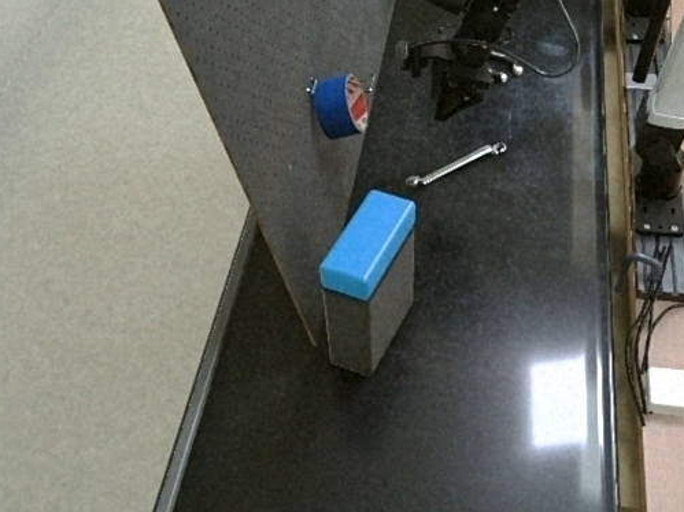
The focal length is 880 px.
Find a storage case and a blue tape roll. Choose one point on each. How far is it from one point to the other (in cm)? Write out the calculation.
Storage case: pixel (374, 278), depth ≈ 105.8 cm
Blue tape roll: pixel (331, 95), depth ≈ 121.6 cm
Gap in the image plane ≈ 26.7 cm
Depth gap = 121.6 − 105.8 = 15.8 cm
Total distance = √(gap in the image plane² + depth gap²) = √(26.7² + 15.8²) = 31.0 cm
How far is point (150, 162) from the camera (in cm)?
263.5
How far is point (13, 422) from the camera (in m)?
2.082
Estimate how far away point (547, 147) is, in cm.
145.7
